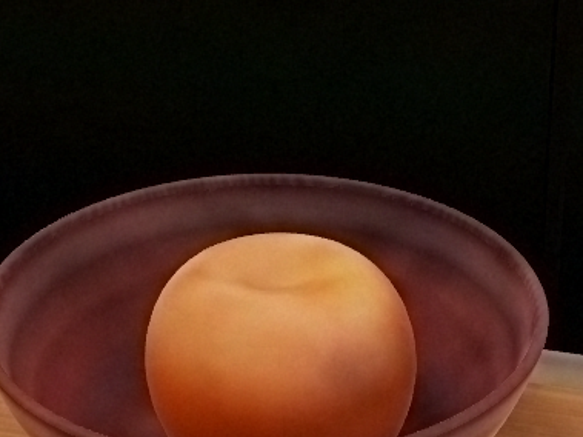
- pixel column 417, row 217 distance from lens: 39.6 cm.
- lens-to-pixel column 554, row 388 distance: 40.9 cm.
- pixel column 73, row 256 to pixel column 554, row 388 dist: 16.2 cm.
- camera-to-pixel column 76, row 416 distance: 35.9 cm.
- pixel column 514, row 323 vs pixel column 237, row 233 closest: Pixel column 514, row 323.
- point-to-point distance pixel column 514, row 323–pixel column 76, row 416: 12.8 cm.
